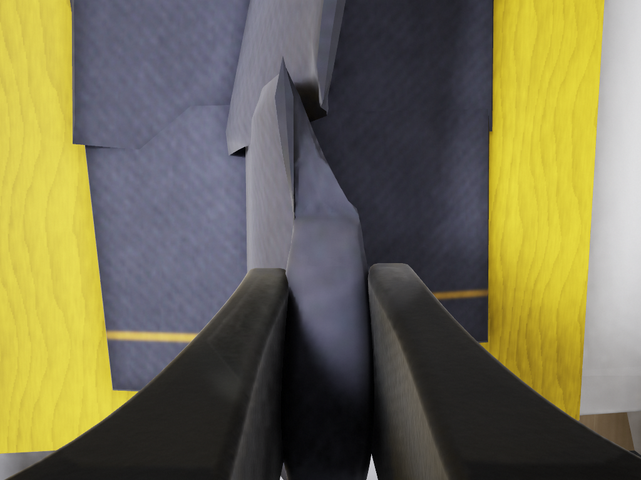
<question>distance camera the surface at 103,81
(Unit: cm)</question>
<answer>17.2</answer>
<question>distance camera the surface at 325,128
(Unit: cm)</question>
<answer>19.2</answer>
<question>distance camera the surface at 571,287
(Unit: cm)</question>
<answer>21.4</answer>
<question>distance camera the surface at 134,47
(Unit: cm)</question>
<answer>17.2</answer>
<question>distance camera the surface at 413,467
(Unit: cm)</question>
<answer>6.3</answer>
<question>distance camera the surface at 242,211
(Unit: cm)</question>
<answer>17.3</answer>
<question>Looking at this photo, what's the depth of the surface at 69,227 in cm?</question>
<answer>19.0</answer>
